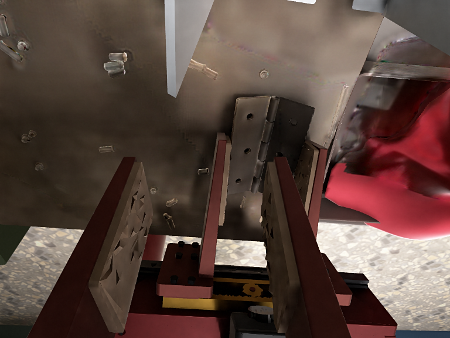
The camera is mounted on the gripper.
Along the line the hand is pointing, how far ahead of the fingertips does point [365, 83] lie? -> 0.188 m
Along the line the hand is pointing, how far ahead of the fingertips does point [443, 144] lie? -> 0.107 m
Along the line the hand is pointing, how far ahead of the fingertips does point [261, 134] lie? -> 0.054 m
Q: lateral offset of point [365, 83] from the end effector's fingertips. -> right 0.133 m
